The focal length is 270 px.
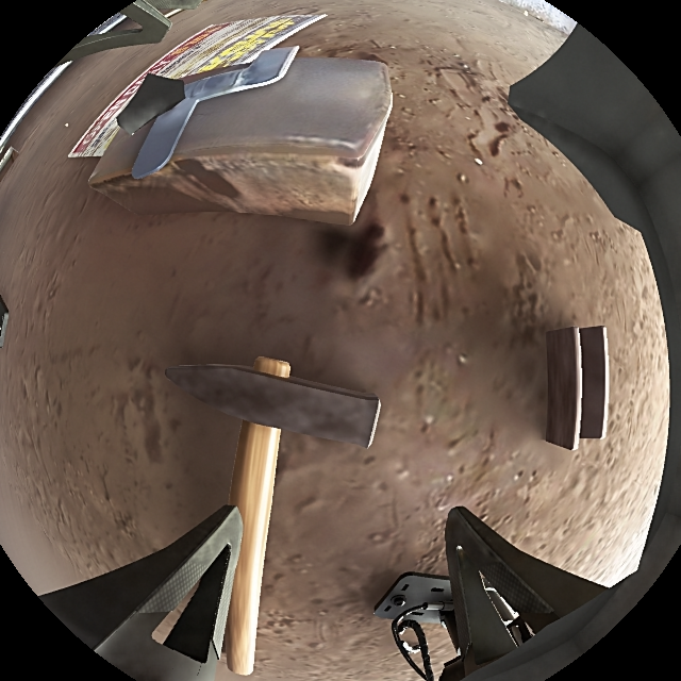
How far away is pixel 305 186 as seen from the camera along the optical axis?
0.156 m

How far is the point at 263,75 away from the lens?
12.6 centimetres

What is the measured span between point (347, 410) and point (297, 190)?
5.73 inches

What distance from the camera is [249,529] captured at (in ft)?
0.516

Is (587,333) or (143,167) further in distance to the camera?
(587,333)

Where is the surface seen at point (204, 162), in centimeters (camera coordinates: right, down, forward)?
(-8.4, -11.1, 13.0)

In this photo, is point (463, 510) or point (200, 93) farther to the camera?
point (200, 93)

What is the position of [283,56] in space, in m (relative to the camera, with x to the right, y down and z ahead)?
(-0.045, -0.224, 0.129)

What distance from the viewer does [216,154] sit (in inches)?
4.92

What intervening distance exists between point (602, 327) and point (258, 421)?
28.3cm

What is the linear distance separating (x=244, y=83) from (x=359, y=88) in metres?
0.084

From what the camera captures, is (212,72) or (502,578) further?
(212,72)

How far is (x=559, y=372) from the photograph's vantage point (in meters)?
0.176

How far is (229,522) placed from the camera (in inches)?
2.86

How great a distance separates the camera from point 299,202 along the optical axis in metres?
0.179

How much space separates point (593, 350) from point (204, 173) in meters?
0.335

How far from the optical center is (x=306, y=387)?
0.161 metres
